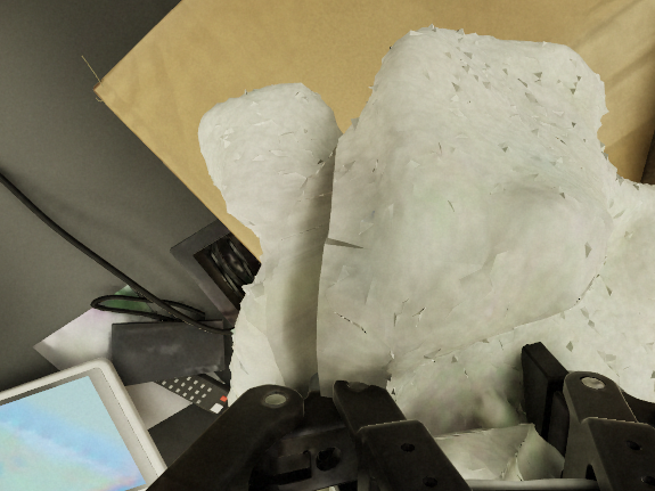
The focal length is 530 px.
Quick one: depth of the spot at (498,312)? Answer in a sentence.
The spot at (498,312) has a depth from the camera of 4.1 in.
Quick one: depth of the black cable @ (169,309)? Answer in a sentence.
The black cable @ (169,309) has a depth from the camera of 23.9 in.
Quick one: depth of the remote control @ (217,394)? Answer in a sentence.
The remote control @ (217,394) has a depth from the camera of 27.3 in.
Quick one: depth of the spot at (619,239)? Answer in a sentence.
The spot at (619,239) has a depth from the camera of 6.4 in.
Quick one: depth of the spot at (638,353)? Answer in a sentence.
The spot at (638,353) has a depth from the camera of 6.1 in.
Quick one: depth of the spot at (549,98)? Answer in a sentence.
The spot at (549,98) has a depth from the camera of 6.3 in.
